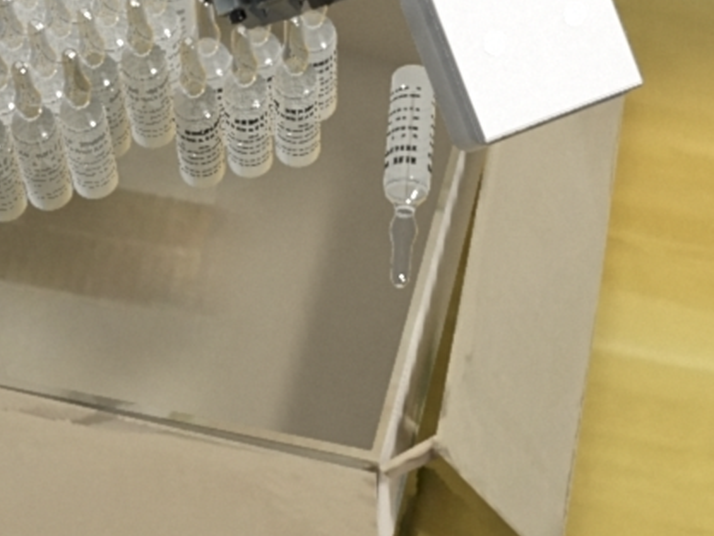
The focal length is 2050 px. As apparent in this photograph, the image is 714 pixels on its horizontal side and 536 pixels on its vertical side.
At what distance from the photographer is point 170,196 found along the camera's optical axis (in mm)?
800

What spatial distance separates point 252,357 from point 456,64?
1.065 ft

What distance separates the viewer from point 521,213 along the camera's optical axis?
27.26 inches

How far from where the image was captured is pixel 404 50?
0.82 m

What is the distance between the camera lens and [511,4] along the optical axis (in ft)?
1.52

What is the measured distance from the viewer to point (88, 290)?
2.563 feet

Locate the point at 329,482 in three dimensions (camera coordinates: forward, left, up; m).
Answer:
(0.636, 0.009, -0.066)

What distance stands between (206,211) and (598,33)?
351mm

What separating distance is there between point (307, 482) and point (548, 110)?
0.21 m

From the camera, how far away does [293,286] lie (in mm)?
783

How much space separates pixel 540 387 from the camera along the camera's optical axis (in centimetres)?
70.4

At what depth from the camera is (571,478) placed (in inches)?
28.72

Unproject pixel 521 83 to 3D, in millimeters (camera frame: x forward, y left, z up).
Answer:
(463, -37, 42)

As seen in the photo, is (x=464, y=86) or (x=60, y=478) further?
(x=60, y=478)

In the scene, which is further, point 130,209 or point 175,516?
point 130,209

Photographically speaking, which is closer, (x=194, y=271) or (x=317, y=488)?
(x=317, y=488)

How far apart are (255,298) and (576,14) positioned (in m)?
0.33
